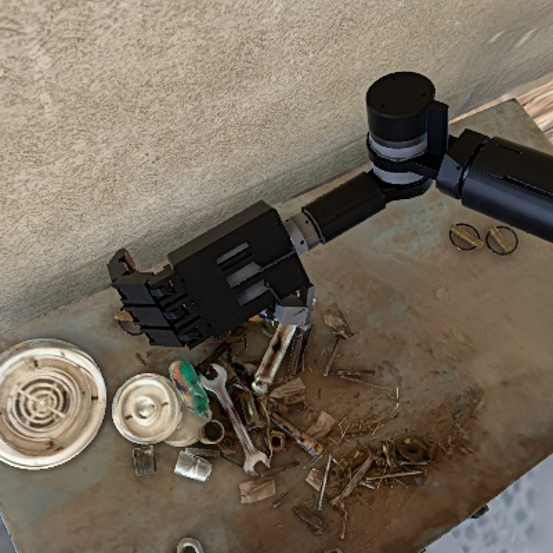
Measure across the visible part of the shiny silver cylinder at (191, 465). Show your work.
Real size ≈ 4.3 cm
Edges: (177, 461), (209, 472)
Apparent size = √((209 − 177)² + (472 − 461)²) = 34 px
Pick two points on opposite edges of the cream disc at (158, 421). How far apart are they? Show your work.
Real size ≈ 11.1 cm
Edges: (124, 383), (180, 446)
Apparent size = √((180 − 124)² + (446 − 383)²) = 84 px
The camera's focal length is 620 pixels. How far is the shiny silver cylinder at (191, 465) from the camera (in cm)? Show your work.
Distance = focal length × real size ÷ apparent size = 620 × 4.3 ÷ 34 = 78.4 cm
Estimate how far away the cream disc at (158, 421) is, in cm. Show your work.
Distance = focal length × real size ÷ apparent size = 620 × 11.1 ÷ 84 = 81.9 cm
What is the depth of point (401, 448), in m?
0.832
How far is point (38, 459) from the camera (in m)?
0.770
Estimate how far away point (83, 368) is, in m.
0.817
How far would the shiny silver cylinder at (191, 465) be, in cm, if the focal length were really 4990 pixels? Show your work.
Distance = focal length × real size ÷ apparent size = 4990 × 4.3 ÷ 34 = 631.1 cm
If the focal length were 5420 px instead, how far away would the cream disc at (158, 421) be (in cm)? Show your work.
Distance = focal length × real size ÷ apparent size = 5420 × 11.1 ÷ 84 = 716.2 cm
